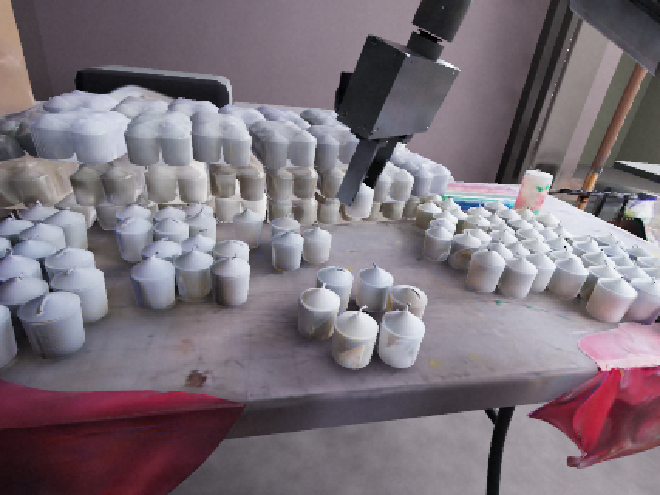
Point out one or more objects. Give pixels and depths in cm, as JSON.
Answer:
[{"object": "pink plastic bag", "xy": [598, 418], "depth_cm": 38.1}, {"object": "white candle", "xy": [62, 328], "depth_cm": 28.5}]

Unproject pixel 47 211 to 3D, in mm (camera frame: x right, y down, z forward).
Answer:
(-332, -42, 439)

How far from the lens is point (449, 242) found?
1.646 feet

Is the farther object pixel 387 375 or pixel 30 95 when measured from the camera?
pixel 30 95

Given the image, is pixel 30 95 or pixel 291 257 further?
pixel 30 95

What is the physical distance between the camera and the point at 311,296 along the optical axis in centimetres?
33.6

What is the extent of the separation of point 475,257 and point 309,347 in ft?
0.773

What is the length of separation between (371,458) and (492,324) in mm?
862

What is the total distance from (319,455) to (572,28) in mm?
2051

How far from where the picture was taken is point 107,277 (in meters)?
0.403

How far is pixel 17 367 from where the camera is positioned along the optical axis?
0.286m

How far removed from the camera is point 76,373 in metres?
0.286

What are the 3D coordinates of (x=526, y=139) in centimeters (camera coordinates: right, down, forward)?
(102.8, -56.0, 192.5)

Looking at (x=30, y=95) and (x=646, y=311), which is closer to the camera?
(x=646, y=311)

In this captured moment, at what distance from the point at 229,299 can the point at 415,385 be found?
7.59 inches

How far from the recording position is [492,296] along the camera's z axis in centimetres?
45.0

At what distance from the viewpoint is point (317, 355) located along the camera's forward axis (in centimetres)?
33.0

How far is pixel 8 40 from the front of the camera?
59.5 centimetres
